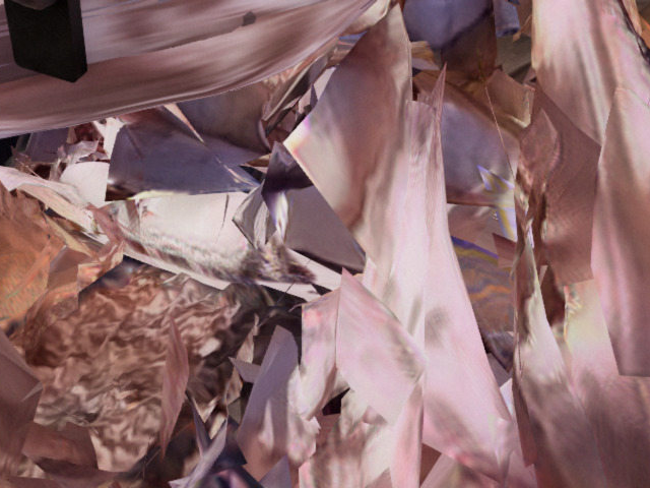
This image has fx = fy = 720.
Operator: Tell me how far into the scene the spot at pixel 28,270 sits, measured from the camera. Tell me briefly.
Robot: The camera is separated from the spot at pixel 28,270 by 15.0 inches.
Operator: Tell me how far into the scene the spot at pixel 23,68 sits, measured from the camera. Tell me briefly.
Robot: The camera is separated from the spot at pixel 23,68 by 9.5 inches.
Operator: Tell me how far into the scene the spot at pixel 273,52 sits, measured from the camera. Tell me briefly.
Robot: The camera is separated from the spot at pixel 273,52 by 8.8 inches.
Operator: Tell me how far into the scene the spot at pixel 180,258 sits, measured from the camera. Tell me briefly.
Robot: The camera is separated from the spot at pixel 180,258 by 15.0 inches.
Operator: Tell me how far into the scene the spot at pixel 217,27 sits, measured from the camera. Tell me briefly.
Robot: The camera is separated from the spot at pixel 217,27 by 8.5 inches.
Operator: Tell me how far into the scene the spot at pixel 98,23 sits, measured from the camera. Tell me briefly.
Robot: The camera is separated from the spot at pixel 98,23 by 8.9 inches.
